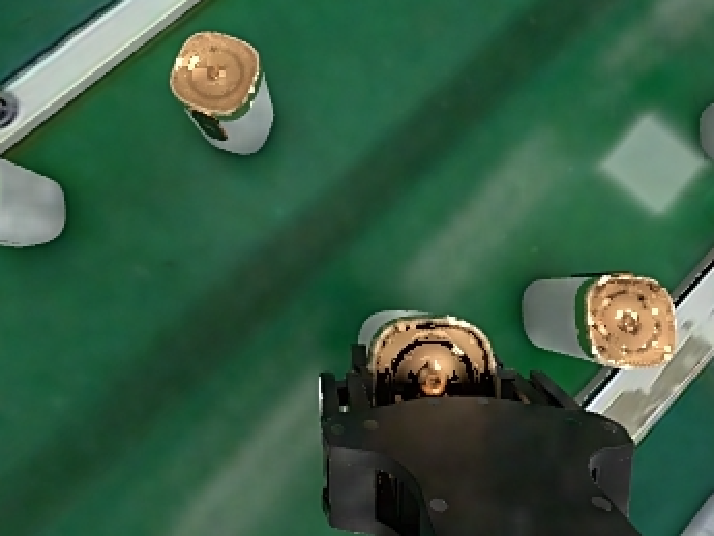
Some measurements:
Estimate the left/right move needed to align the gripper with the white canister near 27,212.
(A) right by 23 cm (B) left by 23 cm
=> B
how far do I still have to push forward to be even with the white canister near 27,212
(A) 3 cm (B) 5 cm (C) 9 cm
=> C
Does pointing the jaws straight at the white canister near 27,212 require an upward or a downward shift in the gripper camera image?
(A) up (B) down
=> A
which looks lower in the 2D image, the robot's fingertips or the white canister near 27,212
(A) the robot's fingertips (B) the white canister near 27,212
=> A
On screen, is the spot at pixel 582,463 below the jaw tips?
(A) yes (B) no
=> A
